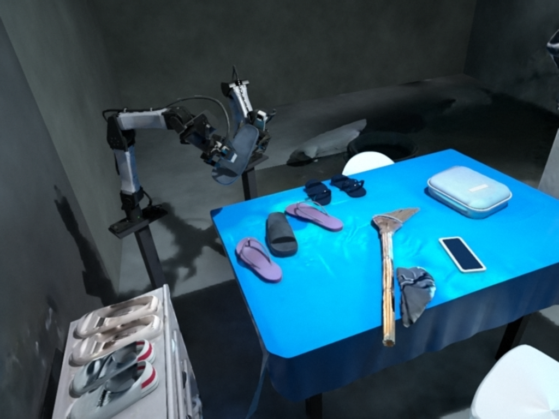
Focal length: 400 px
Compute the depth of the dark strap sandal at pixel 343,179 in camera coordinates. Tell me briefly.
Maybe 1.81 m.

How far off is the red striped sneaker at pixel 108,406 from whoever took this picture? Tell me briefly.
Approximately 1.01 m.

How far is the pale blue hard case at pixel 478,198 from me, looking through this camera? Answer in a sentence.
That's 1.51 m.

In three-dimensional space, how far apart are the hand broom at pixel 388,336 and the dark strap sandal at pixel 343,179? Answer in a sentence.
It's about 0.88 m.

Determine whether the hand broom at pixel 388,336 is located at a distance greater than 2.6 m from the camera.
no

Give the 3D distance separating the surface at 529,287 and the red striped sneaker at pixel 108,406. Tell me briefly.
~1.32 m

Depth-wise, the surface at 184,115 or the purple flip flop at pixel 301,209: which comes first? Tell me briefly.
Closer: the surface at 184,115

